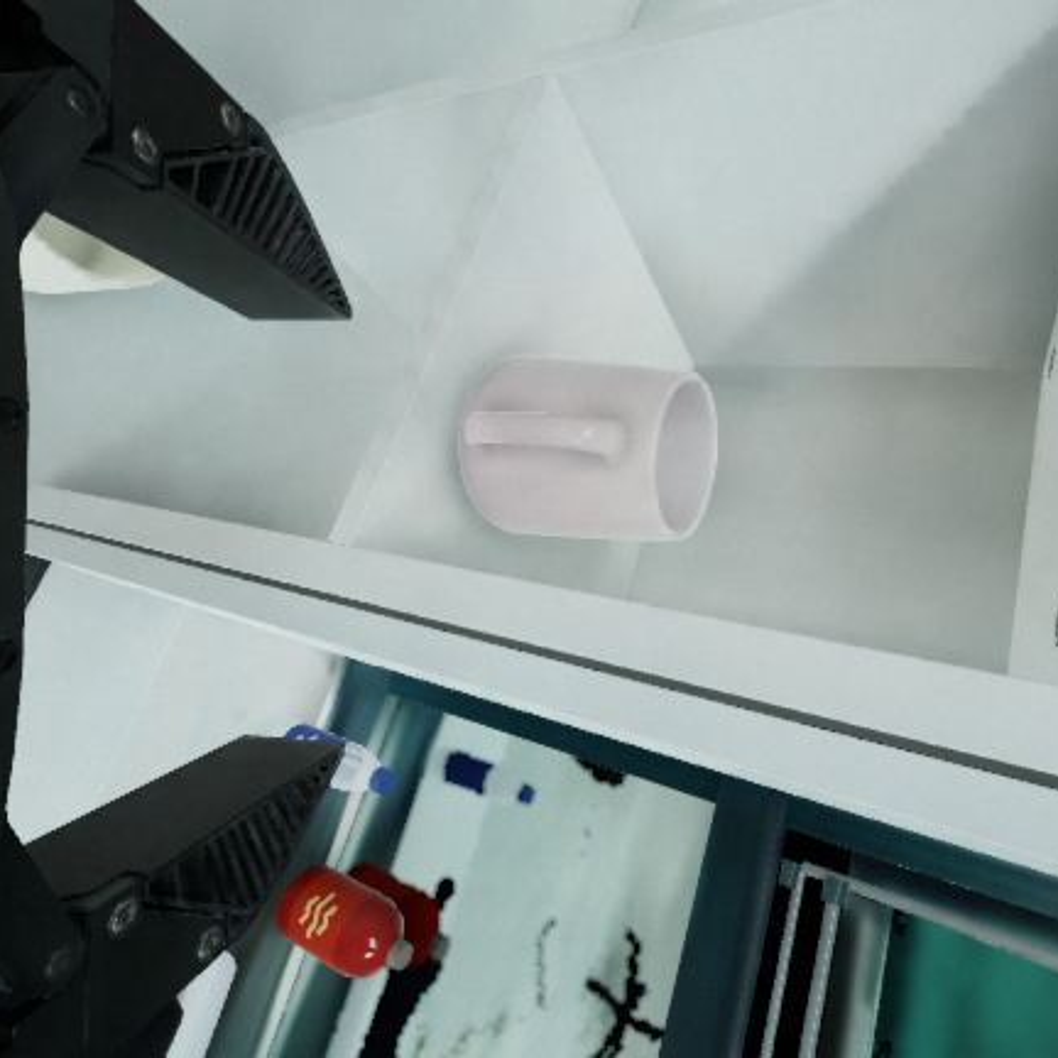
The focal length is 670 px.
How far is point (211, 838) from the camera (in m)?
0.118
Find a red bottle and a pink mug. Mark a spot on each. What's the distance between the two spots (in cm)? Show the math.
Red bottle: pixel (366, 917), depth ≈ 89.4 cm
Pink mug: pixel (559, 451), depth ≈ 27.2 cm
Offset in the image plane ≈ 62.2 cm
Depth offset = 89.4 − 27.2 = 62.2 cm
Distance = √(offset in the image plane² + depth offset²) = √(62.2² + 62.2²) = 88.0 cm
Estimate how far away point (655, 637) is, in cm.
19.1
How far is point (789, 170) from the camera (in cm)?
34.3
